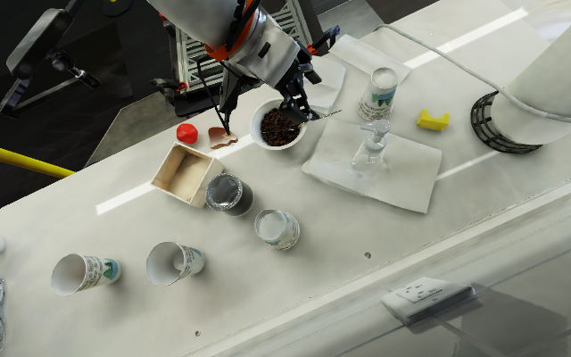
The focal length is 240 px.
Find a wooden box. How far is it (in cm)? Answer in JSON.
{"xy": [183, 172], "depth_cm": 67.3}
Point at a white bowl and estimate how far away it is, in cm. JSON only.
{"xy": [273, 102], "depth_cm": 64.2}
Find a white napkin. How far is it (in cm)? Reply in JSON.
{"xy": [400, 186], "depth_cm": 56.0}
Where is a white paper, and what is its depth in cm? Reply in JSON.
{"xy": [367, 55], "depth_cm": 69.1}
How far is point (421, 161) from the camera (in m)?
0.565
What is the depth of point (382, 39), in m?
0.709
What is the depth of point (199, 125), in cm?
71.9
